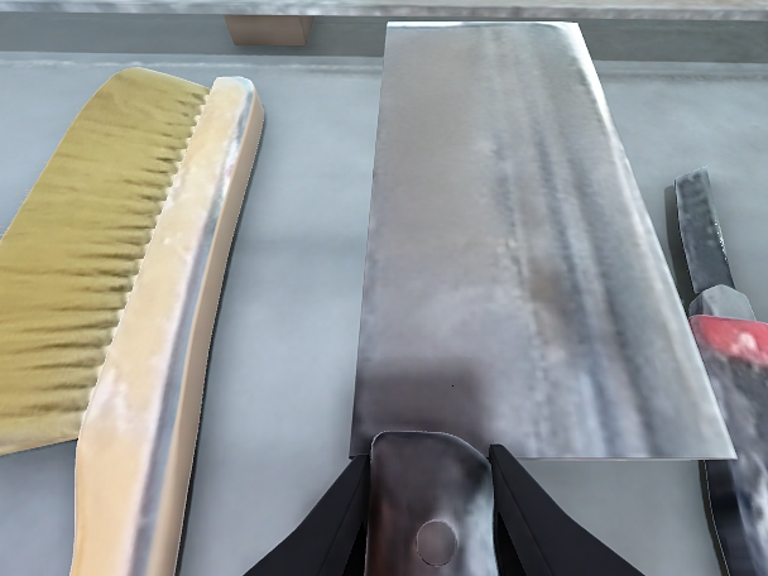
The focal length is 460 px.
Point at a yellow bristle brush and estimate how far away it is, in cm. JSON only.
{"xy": [29, 358], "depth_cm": 17.6}
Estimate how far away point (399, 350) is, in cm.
12.6
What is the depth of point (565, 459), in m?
0.111
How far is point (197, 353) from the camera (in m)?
0.182
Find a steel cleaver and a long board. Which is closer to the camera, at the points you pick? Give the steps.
Steel cleaver: at (455, 358), depth ≈ 12.5 cm
Long board: at (569, 4), depth ≈ 25.7 cm
Compare the depths: 12.5 < 25.7
Closer to the camera: steel cleaver
